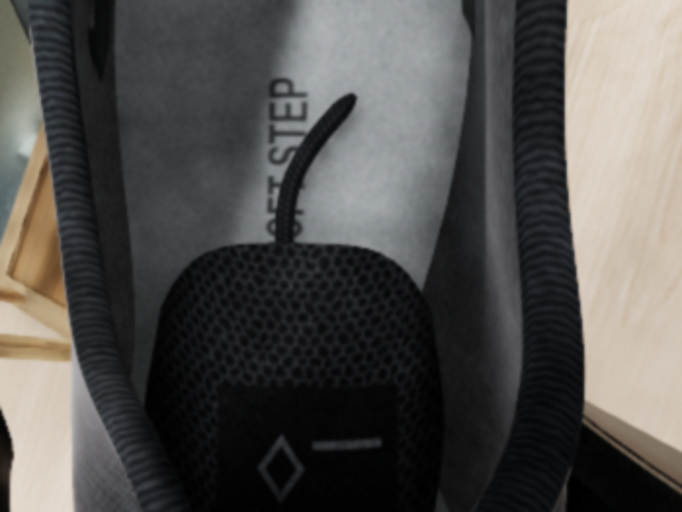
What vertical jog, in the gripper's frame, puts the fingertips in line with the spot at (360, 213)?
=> up by 1.0in
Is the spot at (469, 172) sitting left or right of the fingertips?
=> right
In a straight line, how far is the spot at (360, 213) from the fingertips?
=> approx. 1.9in
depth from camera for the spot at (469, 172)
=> approx. 4.0in
